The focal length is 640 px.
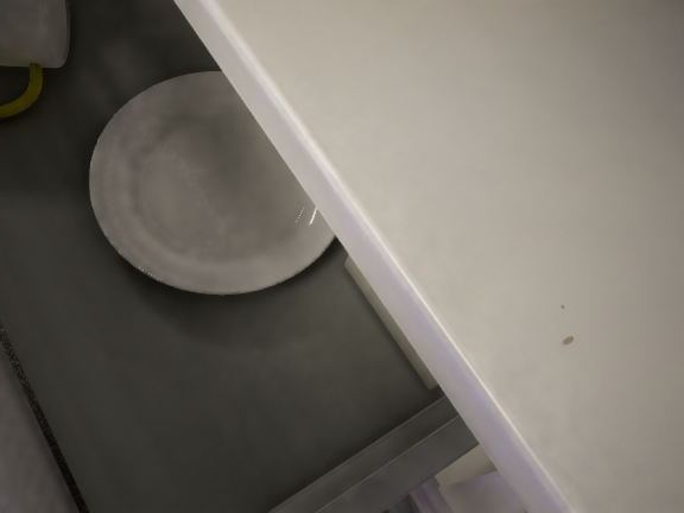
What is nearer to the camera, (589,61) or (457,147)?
(457,147)

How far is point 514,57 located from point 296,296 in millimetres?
221

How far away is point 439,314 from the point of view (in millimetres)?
249

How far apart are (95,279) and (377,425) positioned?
0.22m

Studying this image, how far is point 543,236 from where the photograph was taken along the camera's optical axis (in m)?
0.27

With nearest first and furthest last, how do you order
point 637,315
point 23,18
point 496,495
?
point 637,315
point 496,495
point 23,18

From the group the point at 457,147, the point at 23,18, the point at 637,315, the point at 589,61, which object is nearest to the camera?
the point at 637,315

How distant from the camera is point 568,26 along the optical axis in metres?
0.33

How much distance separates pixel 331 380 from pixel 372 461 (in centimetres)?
6.6

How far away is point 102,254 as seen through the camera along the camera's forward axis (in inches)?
17.40

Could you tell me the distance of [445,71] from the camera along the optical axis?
301mm

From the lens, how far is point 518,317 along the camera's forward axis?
25.4 centimetres

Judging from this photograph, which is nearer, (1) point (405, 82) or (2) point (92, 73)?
(1) point (405, 82)

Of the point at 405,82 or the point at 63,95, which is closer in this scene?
the point at 405,82

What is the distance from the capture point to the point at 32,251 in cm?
43.5

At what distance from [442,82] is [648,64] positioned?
0.11 m

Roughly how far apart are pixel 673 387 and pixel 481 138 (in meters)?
0.13

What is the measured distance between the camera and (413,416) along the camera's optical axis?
42.7 centimetres

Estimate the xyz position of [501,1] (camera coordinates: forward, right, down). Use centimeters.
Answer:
(32.6, 8.1, -12.9)

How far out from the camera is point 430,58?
0.994ft

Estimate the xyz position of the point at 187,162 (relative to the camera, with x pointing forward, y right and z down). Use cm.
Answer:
(47.8, -11.7, -7.2)

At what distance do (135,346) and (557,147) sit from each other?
0.29 meters

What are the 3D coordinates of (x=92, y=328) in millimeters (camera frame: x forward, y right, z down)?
(419, -167, 48)
